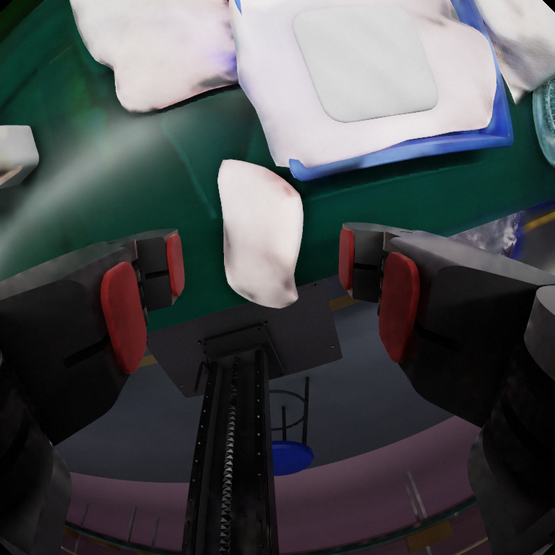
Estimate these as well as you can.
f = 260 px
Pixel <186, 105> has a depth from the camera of 17 centimeters.
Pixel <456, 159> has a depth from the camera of 19 centimeters.
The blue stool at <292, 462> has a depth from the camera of 89 centimeters.
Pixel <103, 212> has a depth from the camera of 19 centimeters.
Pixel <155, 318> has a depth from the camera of 24 centimeters.
